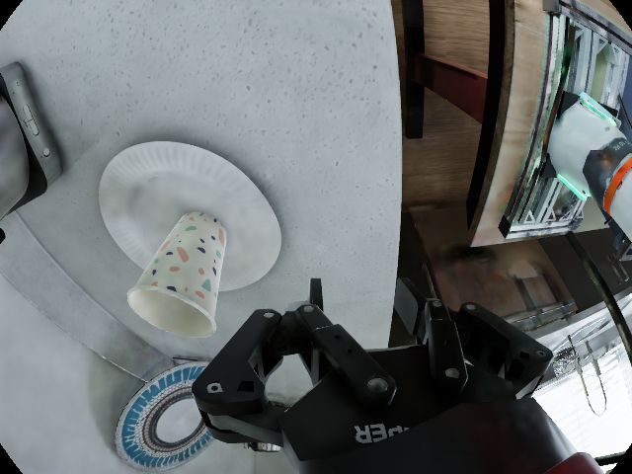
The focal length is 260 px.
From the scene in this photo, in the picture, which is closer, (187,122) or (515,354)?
(515,354)

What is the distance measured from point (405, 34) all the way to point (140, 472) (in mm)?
1623

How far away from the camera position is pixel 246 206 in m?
0.25

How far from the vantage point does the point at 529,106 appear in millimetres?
295

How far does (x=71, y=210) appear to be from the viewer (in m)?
0.25

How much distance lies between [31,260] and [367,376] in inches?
23.49

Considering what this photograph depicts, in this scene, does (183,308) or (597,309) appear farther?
(597,309)

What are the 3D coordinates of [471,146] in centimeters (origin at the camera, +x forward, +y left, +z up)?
(110.8, -79.4, 46.1)

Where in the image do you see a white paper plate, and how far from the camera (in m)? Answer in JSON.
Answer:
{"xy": [130, 180], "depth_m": 0.216}

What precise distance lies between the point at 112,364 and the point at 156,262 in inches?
21.04

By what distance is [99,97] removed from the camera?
160 millimetres

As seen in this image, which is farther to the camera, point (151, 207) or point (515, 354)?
point (151, 207)

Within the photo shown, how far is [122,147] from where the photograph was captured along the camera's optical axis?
201mm

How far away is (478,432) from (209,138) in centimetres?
24.4

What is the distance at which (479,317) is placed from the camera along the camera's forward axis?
4.10 inches

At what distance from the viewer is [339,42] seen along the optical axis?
0.496 feet

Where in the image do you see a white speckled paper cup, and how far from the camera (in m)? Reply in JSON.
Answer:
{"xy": [174, 288], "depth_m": 0.180}

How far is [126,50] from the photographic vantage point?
0.449 feet

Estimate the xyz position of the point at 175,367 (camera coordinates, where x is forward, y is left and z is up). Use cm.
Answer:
(49.3, 32.9, -30.6)
